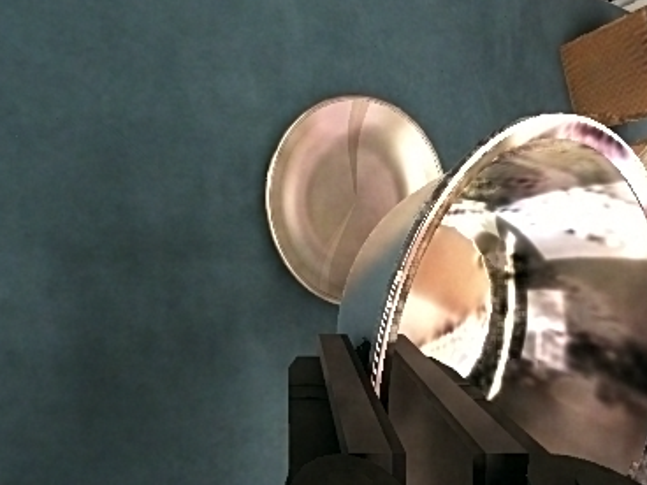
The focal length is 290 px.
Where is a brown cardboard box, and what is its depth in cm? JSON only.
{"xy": [632, 90], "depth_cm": 24.6}
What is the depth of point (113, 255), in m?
0.148
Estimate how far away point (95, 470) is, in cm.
14.4
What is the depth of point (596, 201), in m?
0.096
